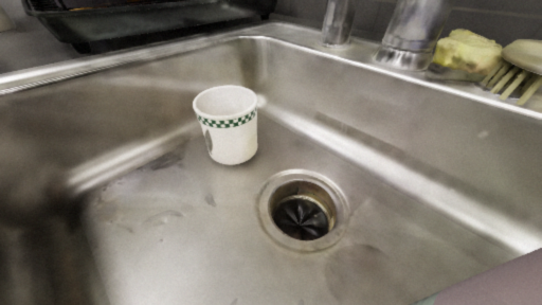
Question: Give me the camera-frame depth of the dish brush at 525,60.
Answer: 15.6 centimeters.

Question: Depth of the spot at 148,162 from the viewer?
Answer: 28.8 centimeters.

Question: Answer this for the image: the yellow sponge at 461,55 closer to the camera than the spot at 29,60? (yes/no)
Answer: Yes.

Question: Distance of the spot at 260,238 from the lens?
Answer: 22.0 centimeters.

